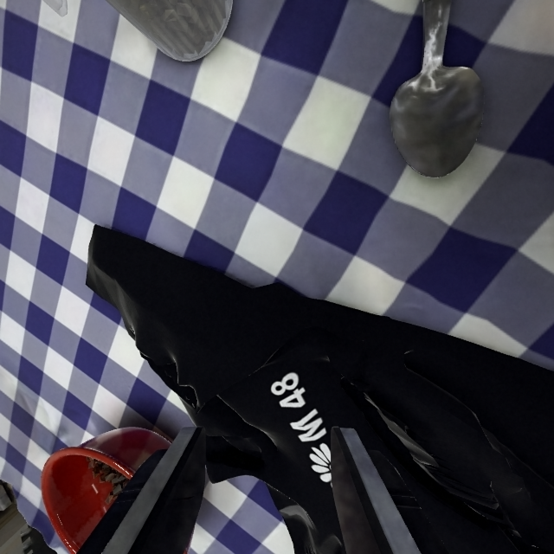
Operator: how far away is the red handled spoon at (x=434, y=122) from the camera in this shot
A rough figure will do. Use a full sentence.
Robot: Measured from the camera, the red handled spoon at (x=434, y=122) is 12 cm away.
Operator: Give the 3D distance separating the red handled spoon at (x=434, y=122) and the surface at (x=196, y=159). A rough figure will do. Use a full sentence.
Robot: The vector from the red handled spoon at (x=434, y=122) to the surface at (x=196, y=159) has a length of 16 cm.
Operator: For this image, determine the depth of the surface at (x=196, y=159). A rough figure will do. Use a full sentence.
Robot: Measured from the camera, the surface at (x=196, y=159) is 16 cm away.
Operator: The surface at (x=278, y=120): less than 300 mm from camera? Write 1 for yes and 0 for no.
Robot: 1
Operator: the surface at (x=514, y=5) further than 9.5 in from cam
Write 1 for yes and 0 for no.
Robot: 0
